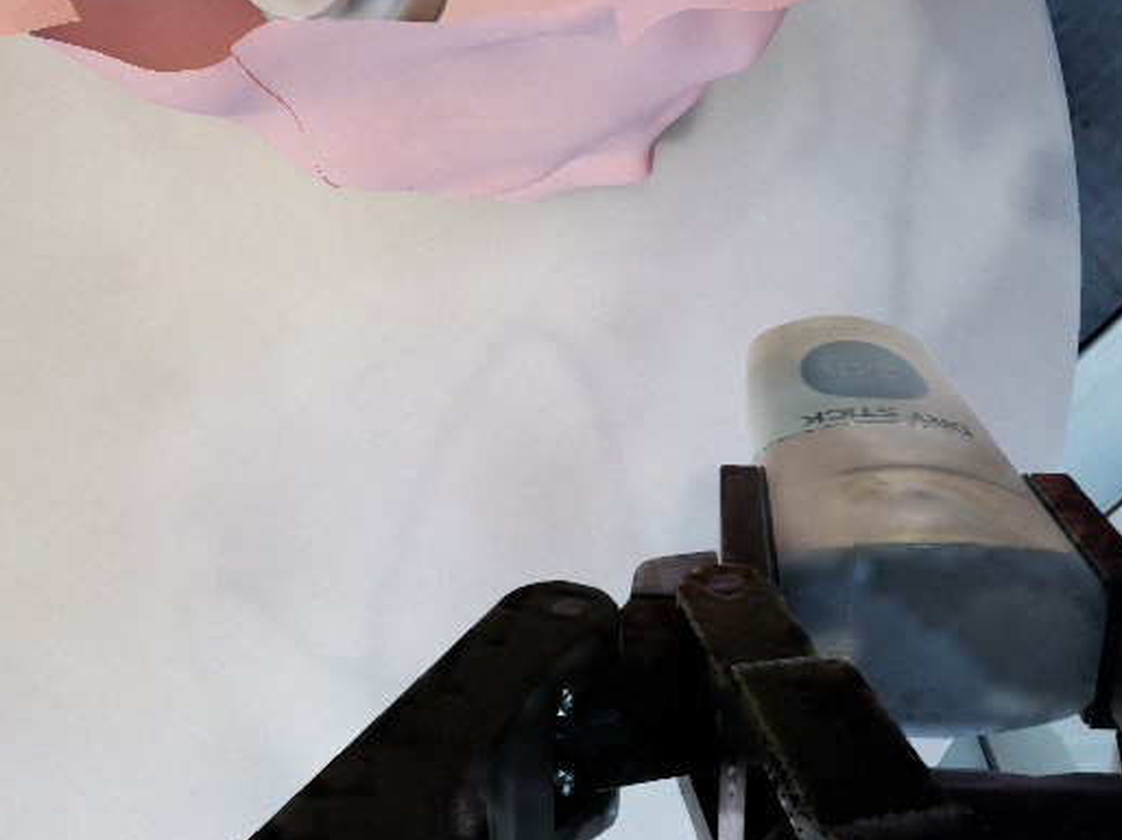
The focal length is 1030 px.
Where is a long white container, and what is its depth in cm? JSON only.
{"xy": [830, 382], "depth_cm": 19.3}
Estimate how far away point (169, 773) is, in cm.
53.0
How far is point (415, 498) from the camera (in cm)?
48.1
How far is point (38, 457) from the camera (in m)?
0.483
